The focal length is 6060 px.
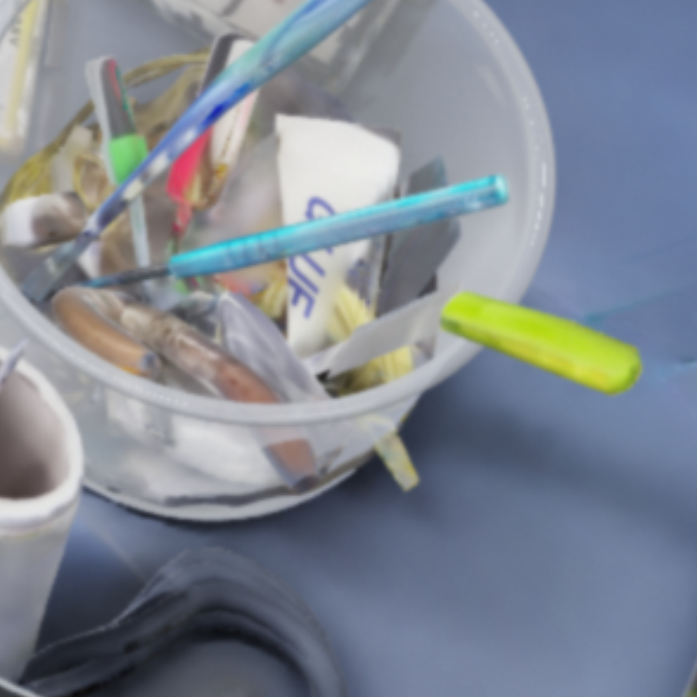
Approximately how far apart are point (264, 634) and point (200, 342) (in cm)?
7.9

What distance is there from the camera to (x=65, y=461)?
148.6 cm

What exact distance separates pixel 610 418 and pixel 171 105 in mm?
145

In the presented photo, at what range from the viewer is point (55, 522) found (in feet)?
4.843

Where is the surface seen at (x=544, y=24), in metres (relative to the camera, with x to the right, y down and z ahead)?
(0.054, -0.090, 1.680)

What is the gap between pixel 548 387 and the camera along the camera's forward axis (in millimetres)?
1631

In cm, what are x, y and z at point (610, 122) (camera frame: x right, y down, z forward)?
(7.2, -6.2, 167.0)

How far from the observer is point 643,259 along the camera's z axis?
1653 mm

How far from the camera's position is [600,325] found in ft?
5.387

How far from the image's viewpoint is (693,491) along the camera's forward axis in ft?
5.331

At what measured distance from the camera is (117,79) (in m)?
1.568

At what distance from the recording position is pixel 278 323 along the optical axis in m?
1.601

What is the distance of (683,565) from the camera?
63.57 inches

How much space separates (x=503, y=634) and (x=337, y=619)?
0.044 metres

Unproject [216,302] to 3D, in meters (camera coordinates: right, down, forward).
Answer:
(-0.034, -0.012, 1.569)
